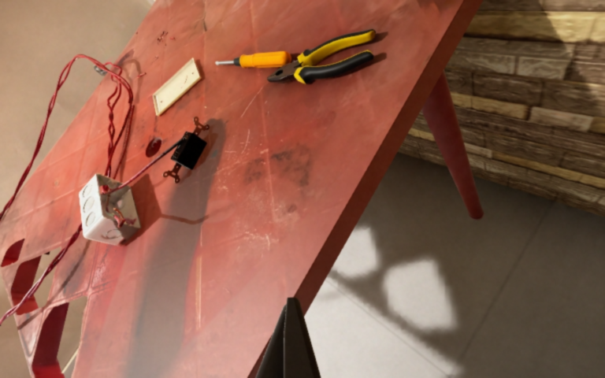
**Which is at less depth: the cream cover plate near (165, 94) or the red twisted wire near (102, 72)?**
cream cover plate

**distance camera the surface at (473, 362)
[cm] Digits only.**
81.4

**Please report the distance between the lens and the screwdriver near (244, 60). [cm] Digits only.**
49.6

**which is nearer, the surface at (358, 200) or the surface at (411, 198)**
surface at (358, 200)

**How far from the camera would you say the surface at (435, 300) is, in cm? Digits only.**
91.0

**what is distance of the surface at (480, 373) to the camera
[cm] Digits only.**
79.8

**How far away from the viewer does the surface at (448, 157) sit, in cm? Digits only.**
63.1

